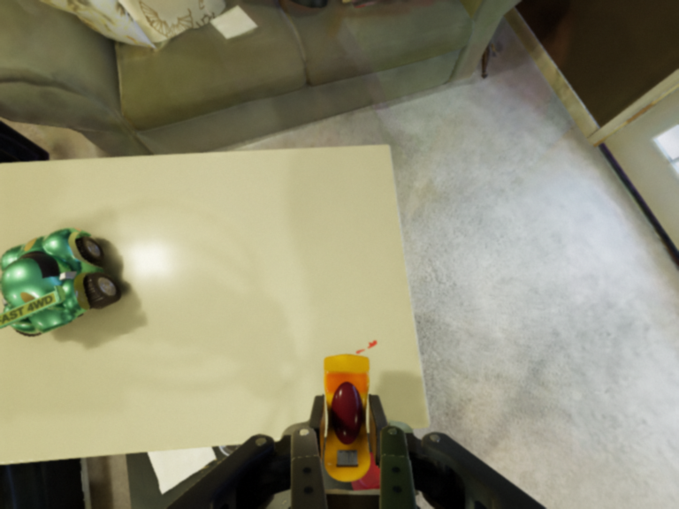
the orange toy car at 345,454 ↔ the green toy car at 41,293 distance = 23 centimeters
the green toy car at 41,293 depth (from camera) = 20 centimeters
pixel 530,240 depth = 147 centimeters
the orange toy car at 345,454 vs pixel 180,176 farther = pixel 180,176
pixel 155,505 compared to pixel 441,250, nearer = pixel 155,505
pixel 441,250 distance from pixel 128,128 = 156 centimeters
pixel 278,43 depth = 125 centimeters
pixel 530,240 ↔ pixel 278,43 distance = 154 centimeters
